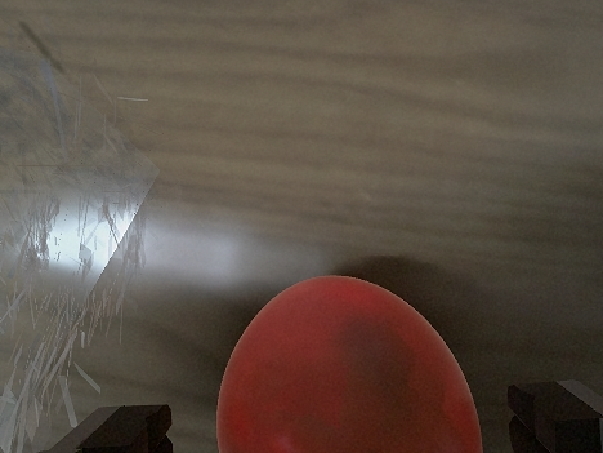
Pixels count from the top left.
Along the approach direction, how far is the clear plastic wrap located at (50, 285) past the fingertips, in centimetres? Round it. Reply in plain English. In the gripper's forward direction, the gap from the tips to the clear plastic wrap located at (50, 285) measures 3 centimetres.
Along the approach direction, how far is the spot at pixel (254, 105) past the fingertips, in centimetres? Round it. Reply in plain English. In the gripper's forward direction, the gap from the tips to the spot at pixel (254, 105) measures 3 centimetres.
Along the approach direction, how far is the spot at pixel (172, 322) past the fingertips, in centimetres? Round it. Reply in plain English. In the gripper's forward direction, the gap from the tips to the spot at pixel (172, 322) measures 3 centimetres.
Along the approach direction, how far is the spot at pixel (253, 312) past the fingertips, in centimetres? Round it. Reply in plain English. In the gripper's forward direction, the gap from the tips to the spot at pixel (253, 312) measures 3 centimetres.
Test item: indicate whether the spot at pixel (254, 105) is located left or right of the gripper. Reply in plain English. To line up with the spot at pixel (254, 105), the gripper must shift left.
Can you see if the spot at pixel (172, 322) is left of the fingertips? yes
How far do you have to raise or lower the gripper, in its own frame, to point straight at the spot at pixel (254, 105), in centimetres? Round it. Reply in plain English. The TCP, moving up or down in the end effector's frame to center on the spot at pixel (254, 105), needs to go 8 centimetres up.
